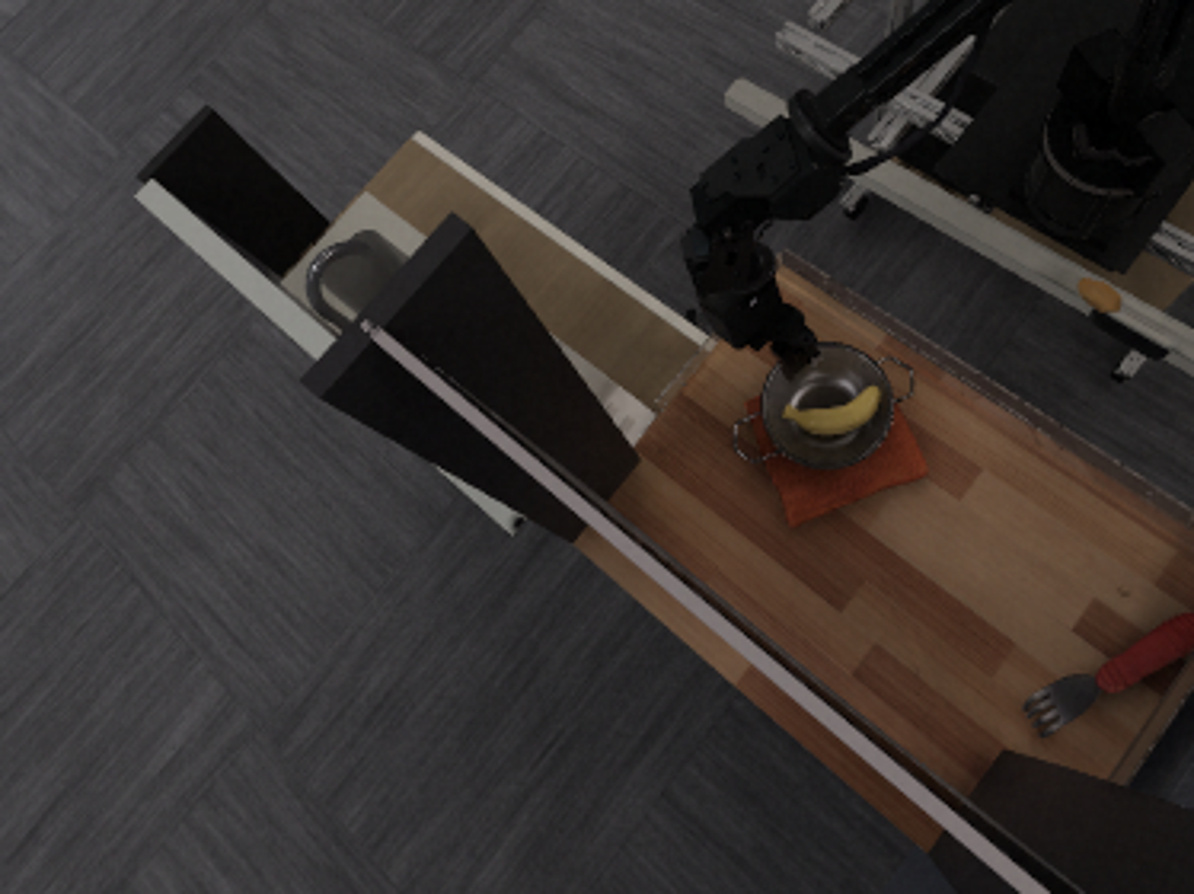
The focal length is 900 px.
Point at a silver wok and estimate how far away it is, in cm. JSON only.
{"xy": [847, 365], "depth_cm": 70.5}
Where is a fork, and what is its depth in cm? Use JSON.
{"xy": [1157, 656], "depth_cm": 60.4}
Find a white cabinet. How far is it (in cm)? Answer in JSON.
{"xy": [490, 186], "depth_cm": 98.4}
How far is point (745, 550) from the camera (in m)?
0.691
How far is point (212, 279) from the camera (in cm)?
160.4
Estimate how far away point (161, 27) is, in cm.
183.4
